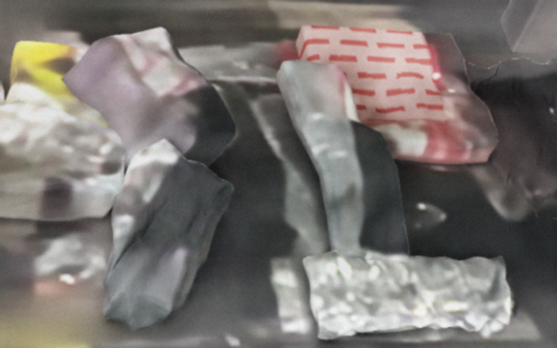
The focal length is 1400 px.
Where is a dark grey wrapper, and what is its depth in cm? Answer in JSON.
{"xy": [159, 271], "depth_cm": 97.4}
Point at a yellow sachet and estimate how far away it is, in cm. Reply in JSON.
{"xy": [30, 66], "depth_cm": 106.5}
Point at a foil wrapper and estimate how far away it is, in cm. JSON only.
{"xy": [479, 294], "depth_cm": 106.5}
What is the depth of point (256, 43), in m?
1.188
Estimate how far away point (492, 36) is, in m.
1.269
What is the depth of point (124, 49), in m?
1.039
